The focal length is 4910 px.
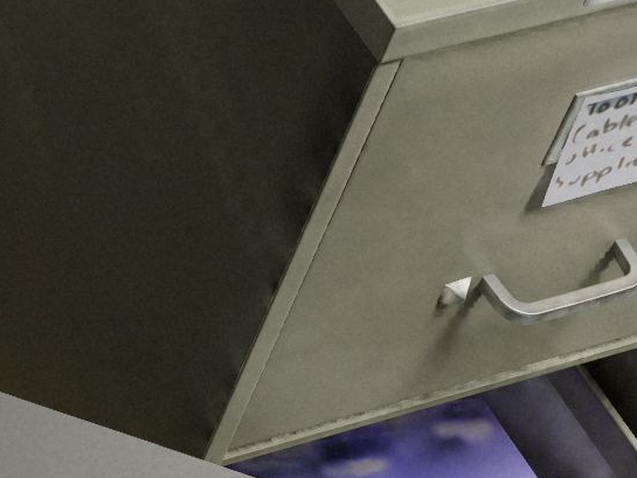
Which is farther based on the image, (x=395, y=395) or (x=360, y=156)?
(x=395, y=395)

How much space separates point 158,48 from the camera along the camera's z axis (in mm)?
2455

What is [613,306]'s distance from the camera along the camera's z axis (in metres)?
2.624

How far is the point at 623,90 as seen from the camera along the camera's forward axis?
2.444 meters

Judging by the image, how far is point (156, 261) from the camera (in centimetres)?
250.1

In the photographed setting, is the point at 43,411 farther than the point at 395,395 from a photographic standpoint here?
No

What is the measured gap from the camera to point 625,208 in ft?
8.350

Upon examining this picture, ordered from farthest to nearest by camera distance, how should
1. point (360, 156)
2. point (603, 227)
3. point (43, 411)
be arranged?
point (603, 227) → point (360, 156) → point (43, 411)

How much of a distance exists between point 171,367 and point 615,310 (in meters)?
0.263

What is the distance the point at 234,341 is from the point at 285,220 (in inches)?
3.61

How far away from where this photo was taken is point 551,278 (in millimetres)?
2561

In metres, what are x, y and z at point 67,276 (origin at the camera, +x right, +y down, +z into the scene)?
(-0.132, 0.020, 2.579)

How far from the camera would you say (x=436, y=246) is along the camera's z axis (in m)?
2.468

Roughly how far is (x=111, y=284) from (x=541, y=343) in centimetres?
23.8

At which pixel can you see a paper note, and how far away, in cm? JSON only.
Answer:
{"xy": [604, 160], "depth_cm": 248.5}

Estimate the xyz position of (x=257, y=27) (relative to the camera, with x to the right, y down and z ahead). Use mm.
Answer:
(-29, -102, 2375)

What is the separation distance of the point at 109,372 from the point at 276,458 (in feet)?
0.752

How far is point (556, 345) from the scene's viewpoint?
2623 millimetres
